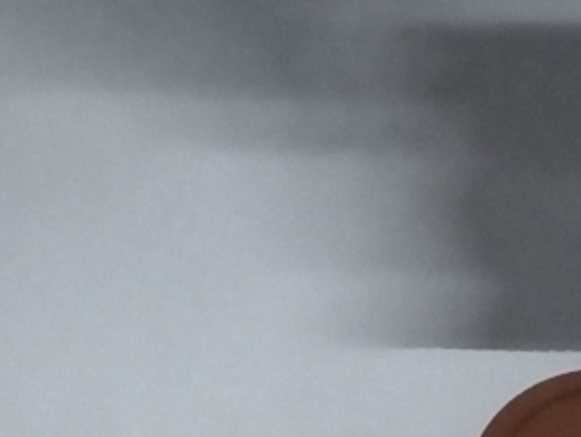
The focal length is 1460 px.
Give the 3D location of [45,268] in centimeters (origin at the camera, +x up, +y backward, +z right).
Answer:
(-0.6, -18.9, -3.2)

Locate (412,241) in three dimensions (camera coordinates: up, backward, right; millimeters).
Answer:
(-3, -186, 16)

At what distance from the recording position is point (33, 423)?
21.5 centimetres

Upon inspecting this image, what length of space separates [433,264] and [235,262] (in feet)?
0.084

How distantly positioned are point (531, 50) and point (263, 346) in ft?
0.200

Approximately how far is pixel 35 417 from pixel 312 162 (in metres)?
0.066

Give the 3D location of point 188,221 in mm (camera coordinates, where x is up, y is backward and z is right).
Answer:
(0, -183, -13)

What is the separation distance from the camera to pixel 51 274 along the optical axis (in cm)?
19.0

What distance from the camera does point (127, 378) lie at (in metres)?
0.207

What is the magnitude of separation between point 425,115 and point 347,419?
0.202 ft

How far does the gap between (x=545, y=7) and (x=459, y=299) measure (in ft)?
0.163

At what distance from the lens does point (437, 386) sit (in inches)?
8.25

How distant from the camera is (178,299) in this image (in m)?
0.194

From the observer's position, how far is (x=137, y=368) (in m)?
0.205

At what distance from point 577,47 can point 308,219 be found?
0.132 feet

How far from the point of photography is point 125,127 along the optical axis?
0.560 ft

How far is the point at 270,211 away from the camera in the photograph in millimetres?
182

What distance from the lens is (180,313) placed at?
196mm
